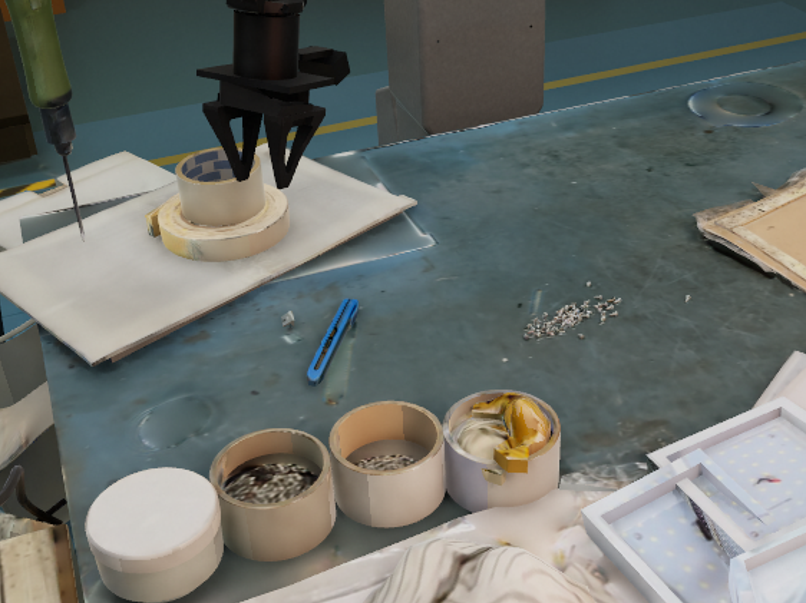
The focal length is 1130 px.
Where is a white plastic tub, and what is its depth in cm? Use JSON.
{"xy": [195, 566], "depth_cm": 76.5}
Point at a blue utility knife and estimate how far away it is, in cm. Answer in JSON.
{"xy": [347, 317], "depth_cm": 105.6}
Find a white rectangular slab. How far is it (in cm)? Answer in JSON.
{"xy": [98, 280], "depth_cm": 111.0}
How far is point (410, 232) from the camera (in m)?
1.209
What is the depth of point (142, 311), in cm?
105.7
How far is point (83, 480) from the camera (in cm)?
88.9
